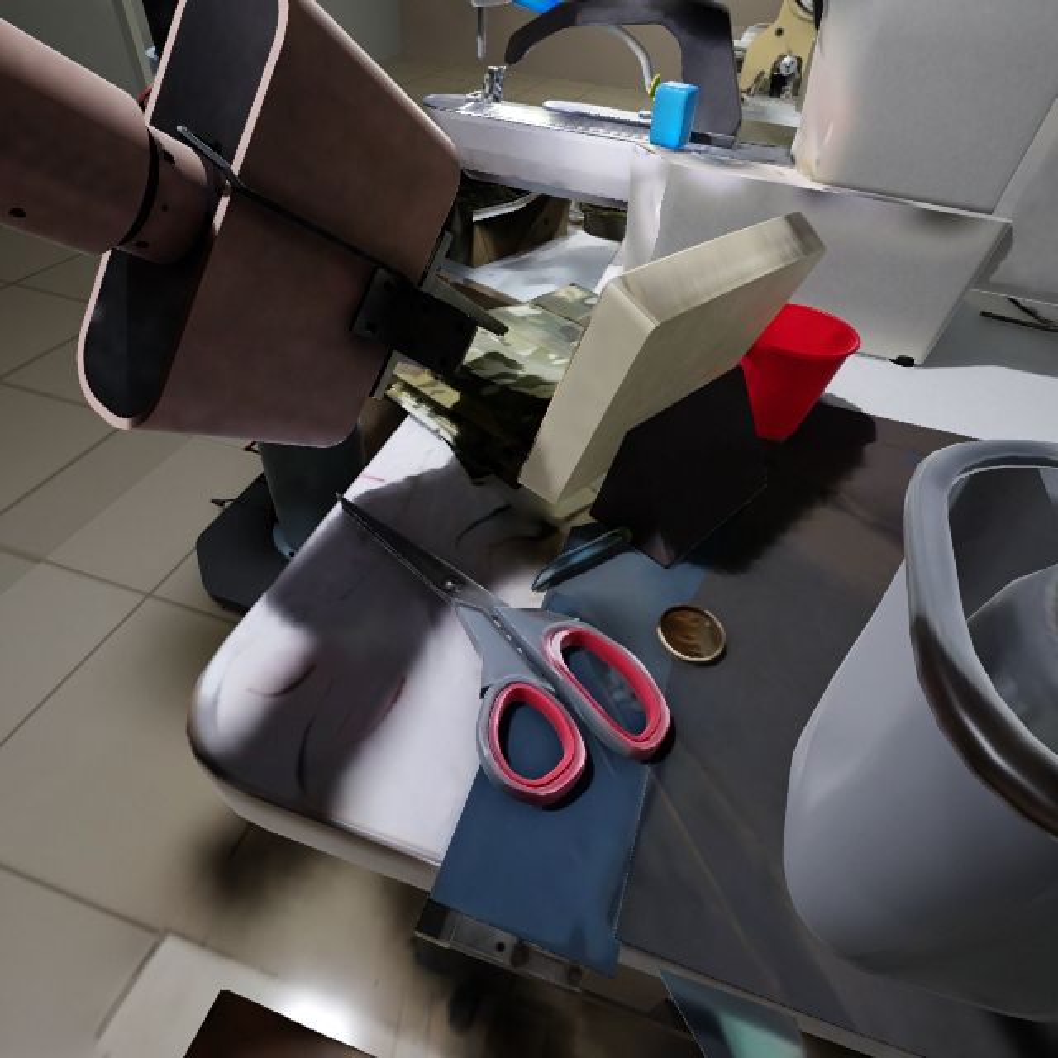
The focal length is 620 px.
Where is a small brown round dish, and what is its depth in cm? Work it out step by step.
Location: (706, 633)
Endpoints: (657, 634), (725, 634)
Size in the image = 725 - 657 = 68 px
Physical size ≈ 3.4 cm
Depth = focal length * physical size / size in the image = 620 * 3.4 / 68 = 31.0 cm
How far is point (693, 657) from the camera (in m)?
0.290
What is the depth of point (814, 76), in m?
0.461
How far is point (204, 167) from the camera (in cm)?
19.1
